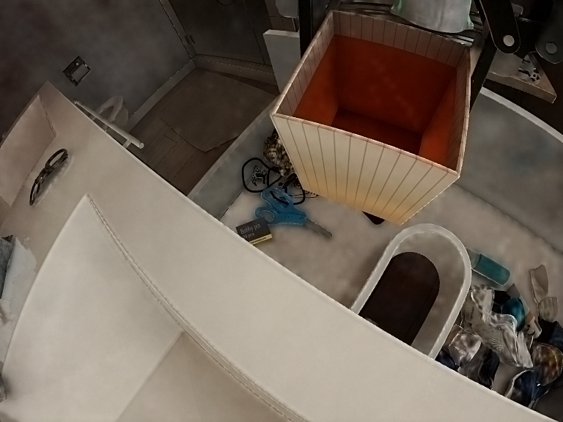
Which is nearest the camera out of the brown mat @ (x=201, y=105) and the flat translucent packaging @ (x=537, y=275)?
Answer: the flat translucent packaging
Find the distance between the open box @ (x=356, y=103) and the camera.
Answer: 16.4 centimeters
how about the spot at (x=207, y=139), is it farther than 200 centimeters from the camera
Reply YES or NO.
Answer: NO
